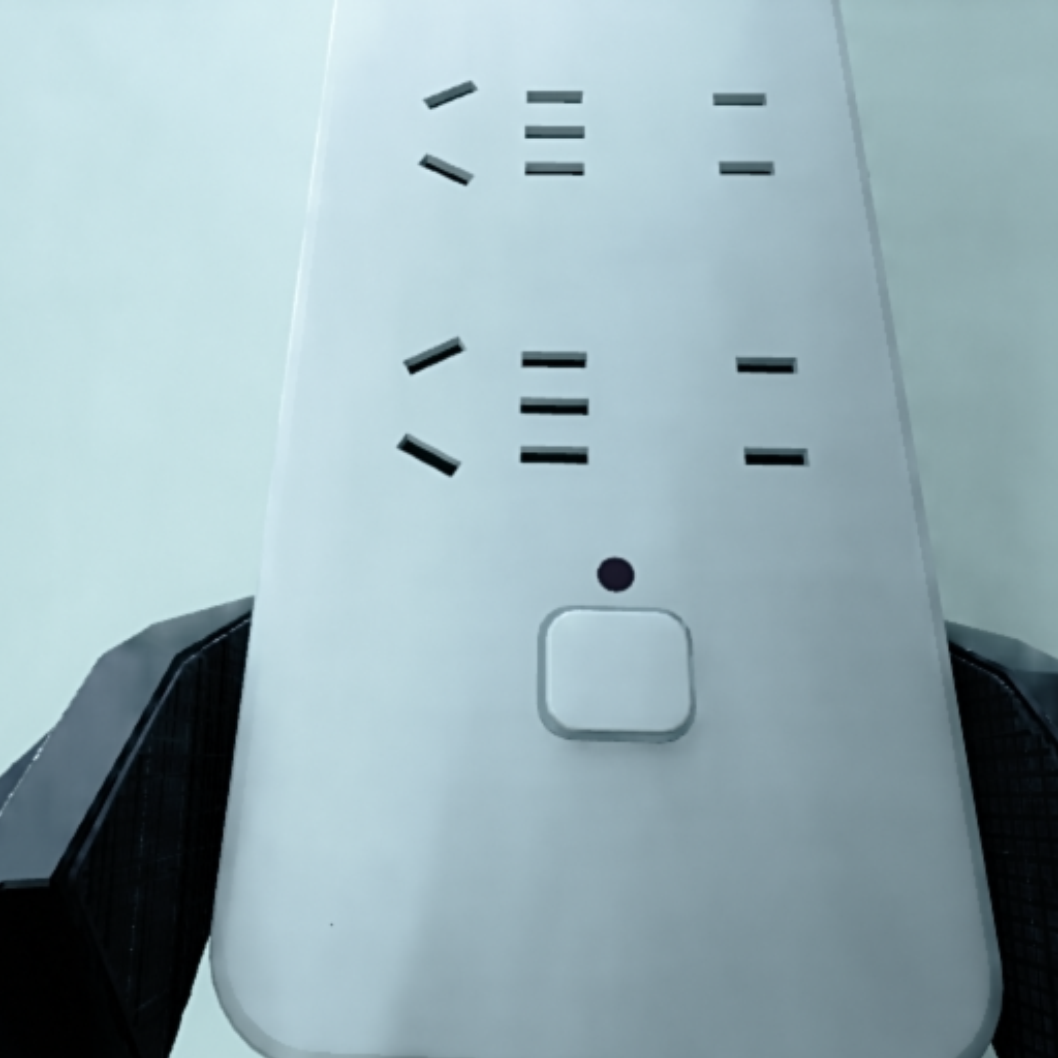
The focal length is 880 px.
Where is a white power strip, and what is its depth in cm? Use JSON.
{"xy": [561, 310], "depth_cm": 9.9}
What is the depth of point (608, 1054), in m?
0.072
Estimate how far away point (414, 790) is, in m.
0.080
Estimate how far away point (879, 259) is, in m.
0.101
